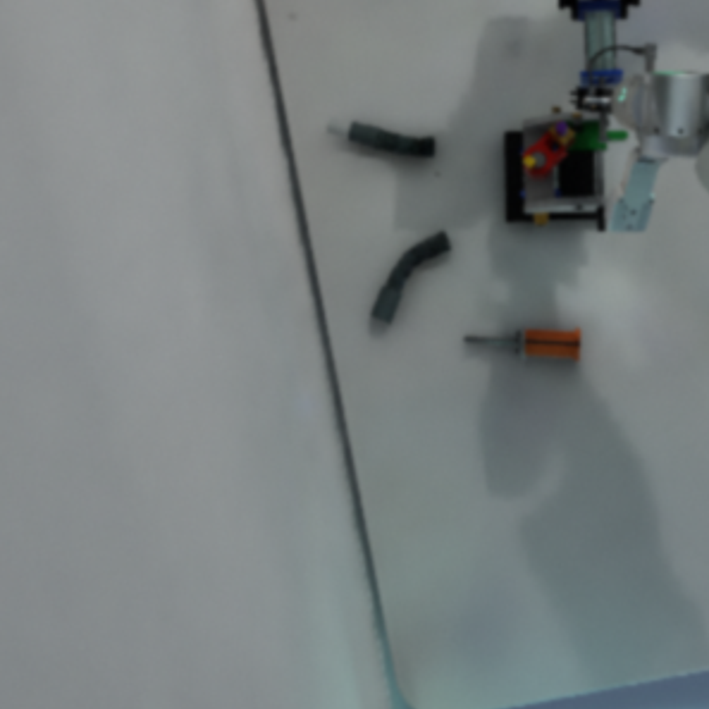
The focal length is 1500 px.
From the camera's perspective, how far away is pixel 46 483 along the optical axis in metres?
0.870

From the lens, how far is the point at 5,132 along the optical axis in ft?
3.005

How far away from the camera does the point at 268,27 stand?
1.986 meters

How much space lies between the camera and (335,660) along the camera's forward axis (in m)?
1.570

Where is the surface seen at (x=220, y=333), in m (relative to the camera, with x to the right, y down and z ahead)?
(-0.120, -0.020, 1.363)

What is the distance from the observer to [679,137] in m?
1.358

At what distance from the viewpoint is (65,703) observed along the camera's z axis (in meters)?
0.836

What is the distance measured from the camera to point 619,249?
5.940 ft

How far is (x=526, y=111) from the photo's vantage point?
1.838m

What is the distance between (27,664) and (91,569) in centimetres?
12.6

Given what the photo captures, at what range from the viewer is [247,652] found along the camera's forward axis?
1.230 meters

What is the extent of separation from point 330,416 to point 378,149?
0.334 m

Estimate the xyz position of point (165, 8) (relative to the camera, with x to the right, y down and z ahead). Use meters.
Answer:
(-0.178, -0.327, 1.409)

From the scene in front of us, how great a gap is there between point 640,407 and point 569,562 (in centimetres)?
20.3

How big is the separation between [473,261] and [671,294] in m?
0.243

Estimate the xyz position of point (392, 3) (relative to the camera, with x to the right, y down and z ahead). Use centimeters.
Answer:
(4.8, -44.3, 187.3)
